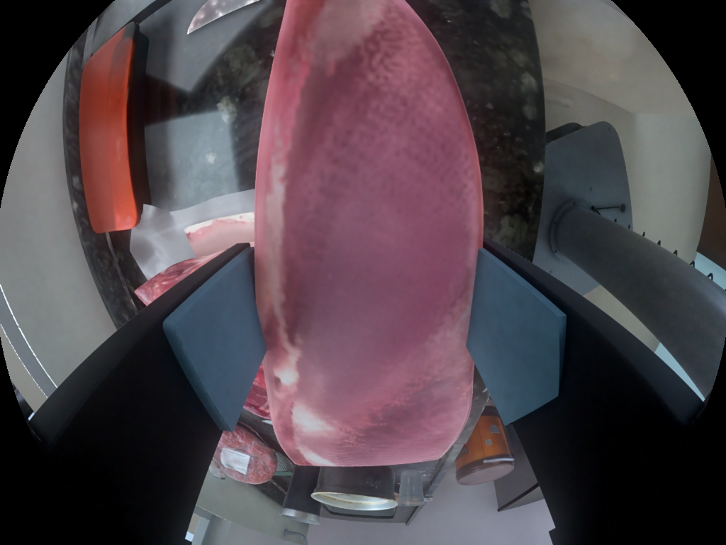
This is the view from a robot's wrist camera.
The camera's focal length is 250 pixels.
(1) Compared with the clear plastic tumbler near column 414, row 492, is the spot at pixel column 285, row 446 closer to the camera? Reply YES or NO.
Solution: YES
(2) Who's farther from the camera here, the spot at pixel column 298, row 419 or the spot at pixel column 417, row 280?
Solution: spot at pixel column 298, row 419
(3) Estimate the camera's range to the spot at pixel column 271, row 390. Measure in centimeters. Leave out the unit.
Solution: 7.8
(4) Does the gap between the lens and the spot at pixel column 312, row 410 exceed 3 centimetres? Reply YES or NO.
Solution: YES
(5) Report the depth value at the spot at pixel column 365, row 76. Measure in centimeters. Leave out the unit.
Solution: 4.2
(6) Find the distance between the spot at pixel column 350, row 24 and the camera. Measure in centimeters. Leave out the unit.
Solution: 3.5
